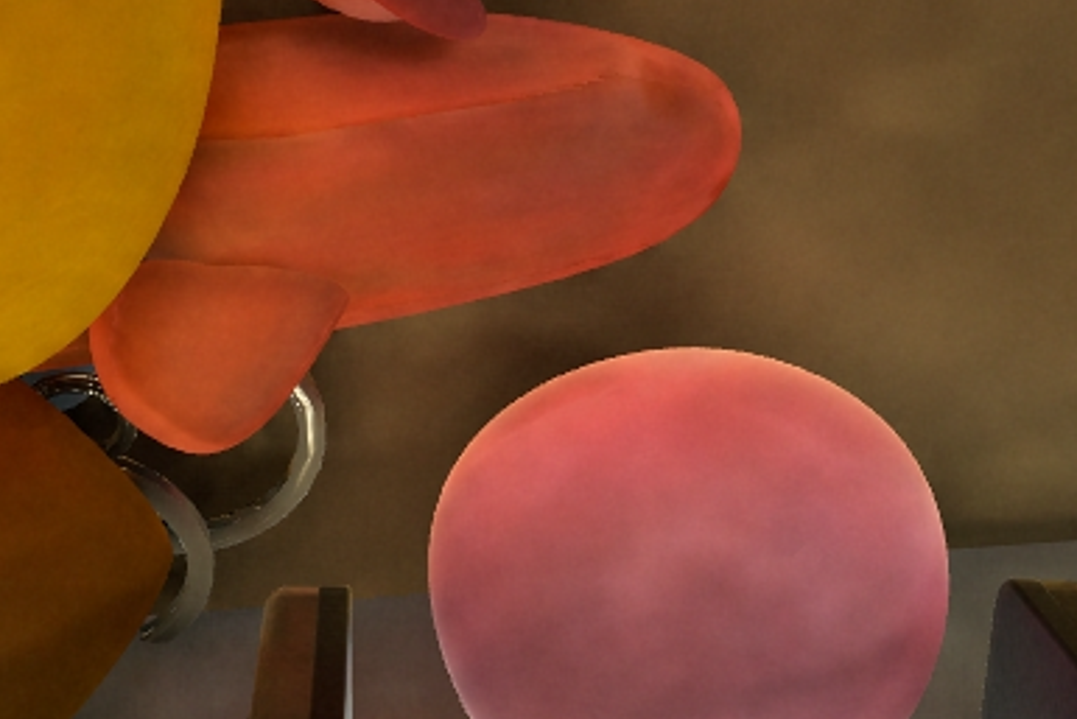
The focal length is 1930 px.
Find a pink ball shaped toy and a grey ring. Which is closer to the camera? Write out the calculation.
Pink ball shaped toy: at (619, 544), depth ≈ 14.2 cm
Grey ring: at (289, 485), depth ≈ 18.0 cm
Compare the depths: 14.2 < 18.0
Closer to the camera: pink ball shaped toy
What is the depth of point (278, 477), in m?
0.184
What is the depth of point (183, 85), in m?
0.109
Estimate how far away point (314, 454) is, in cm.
17.7
